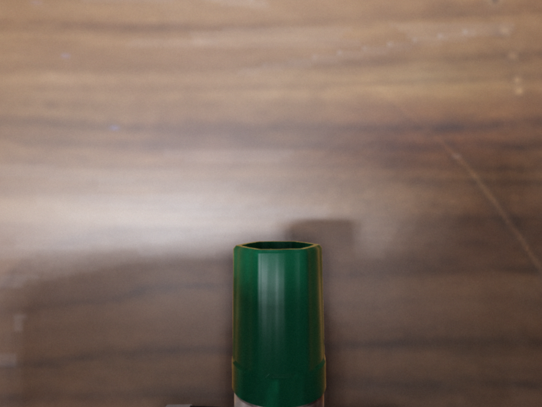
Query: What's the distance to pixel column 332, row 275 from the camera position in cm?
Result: It's 9.5cm away.
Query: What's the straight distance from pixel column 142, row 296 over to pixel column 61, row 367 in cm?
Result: About 2.7cm apart.
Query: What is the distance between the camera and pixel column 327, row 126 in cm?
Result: That's 9.5cm.
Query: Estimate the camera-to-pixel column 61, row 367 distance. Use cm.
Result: Its depth is about 9.8cm.
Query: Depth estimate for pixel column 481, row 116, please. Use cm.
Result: I'd say 9.4cm.
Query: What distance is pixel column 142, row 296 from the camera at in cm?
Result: About 9.7cm from the camera.
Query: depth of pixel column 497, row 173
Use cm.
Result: About 9.4cm.
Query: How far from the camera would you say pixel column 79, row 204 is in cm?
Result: Around 9.8cm.
